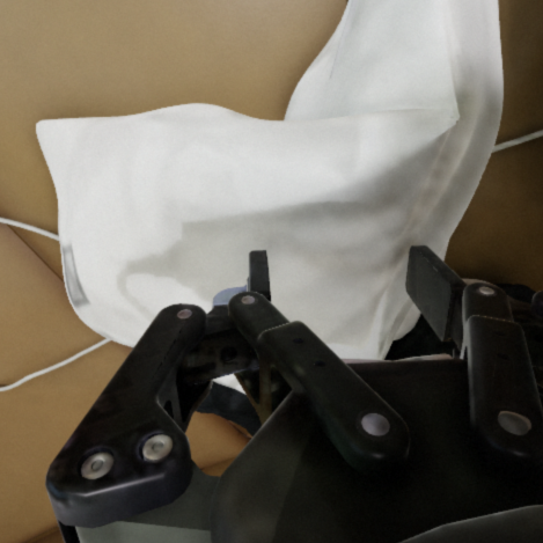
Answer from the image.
Query: between point <180, 70> and point <80, 485> which is further from camera
Result: point <180, 70>
Query: For this image, is point <266, 183> less than 30 centimetres away from the camera?
Result: yes
Query: Point <425, 374> closer than point <60, 416>?
Result: yes
Query: what depth is point <439, 475> at
Result: 7.2 centimetres
Query: Point <472, 181> is how far from the camera?
Result: 15.6 centimetres
Query: How far is point <80, 485> located from point <266, 183>?
Result: 10.0 centimetres
